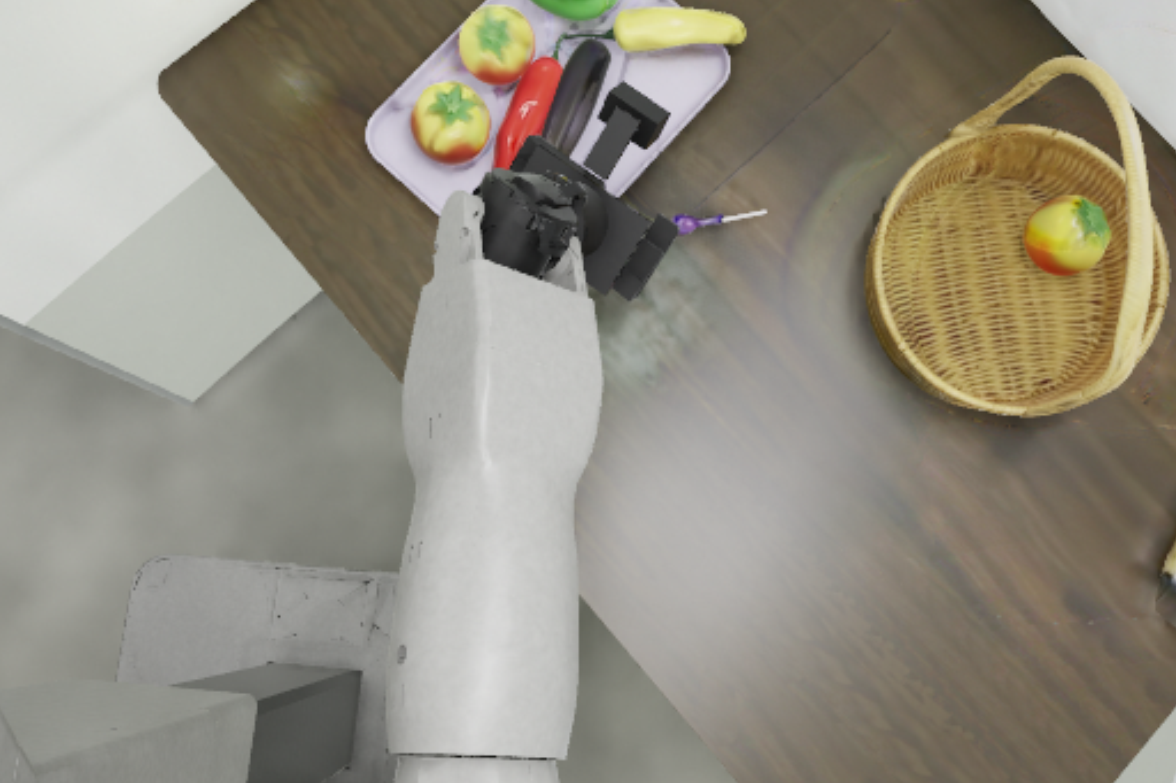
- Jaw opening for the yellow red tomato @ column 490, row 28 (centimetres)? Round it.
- Around 7 centimetres, I'd say.
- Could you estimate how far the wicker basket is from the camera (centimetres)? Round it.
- Somewhere near 102 centimetres.
